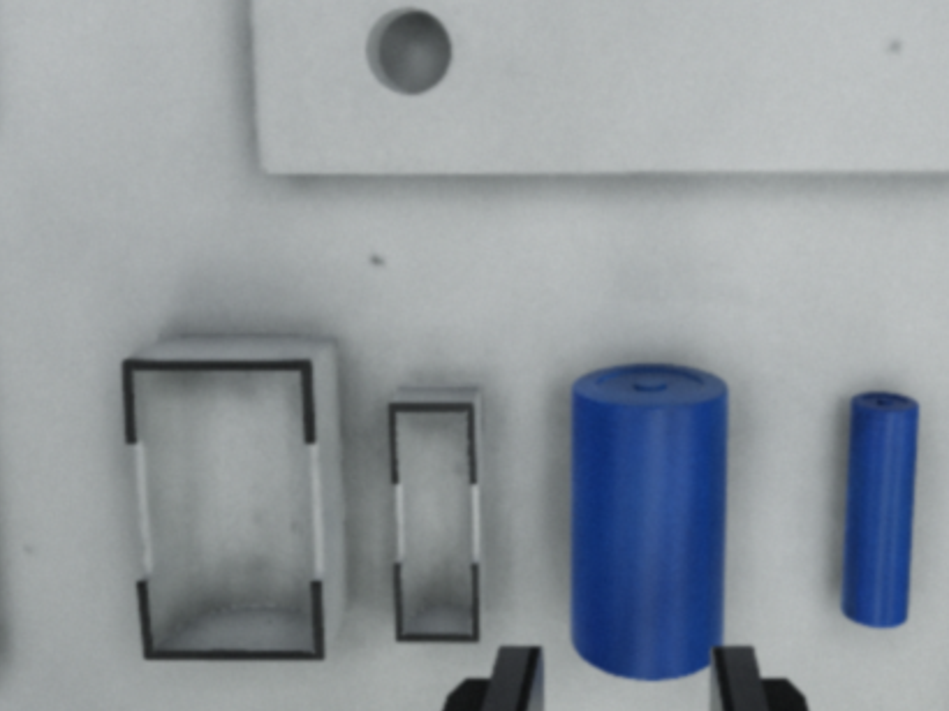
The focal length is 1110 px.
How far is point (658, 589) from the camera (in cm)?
22.1
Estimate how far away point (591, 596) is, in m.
0.227
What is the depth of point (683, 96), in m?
0.224
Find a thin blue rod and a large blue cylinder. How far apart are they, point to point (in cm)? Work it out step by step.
Thin blue rod: pixel (894, 427), depth ≈ 23.4 cm
Large blue cylinder: pixel (663, 473), depth ≈ 21.7 cm
Offset in the image plane ≈ 5.0 cm
Depth offset = 23.4 - 21.7 = 1.7 cm
Straight-line distance = √(offset in the image plane² + depth offset²) = √(5.0² + 1.7²) = 5.3 cm
